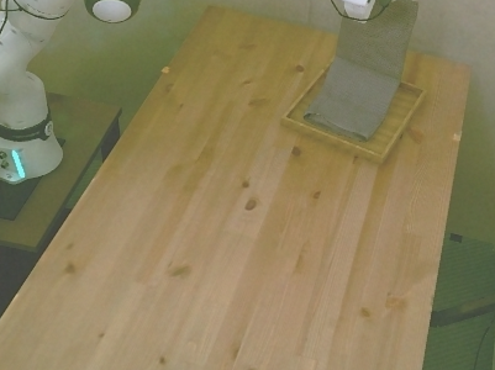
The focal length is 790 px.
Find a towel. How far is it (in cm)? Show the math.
Location: (367, 61)
Opposite edges: (335, 50), (400, 76)
Apparent size = √((400 − 335)² + (76 − 50)²) = 70 px
True size ≈ 17.4 cm
Distance = focal length × true size ÷ apparent size = 790 × 17.4 ÷ 70 = 196.4 cm
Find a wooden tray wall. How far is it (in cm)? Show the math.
Location: (299, 126)
Opposite edges: (284, 121), (383, 161)
Apparent size = √((383 − 284)² + (161 − 121)²) = 107 px
True size ≈ 25.2 cm
Distance = focal length × true size ÷ apparent size = 790 × 25.2 ÷ 107 = 186.1 cm
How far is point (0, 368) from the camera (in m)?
1.323
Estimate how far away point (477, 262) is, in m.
2.603
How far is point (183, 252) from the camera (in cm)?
154.9
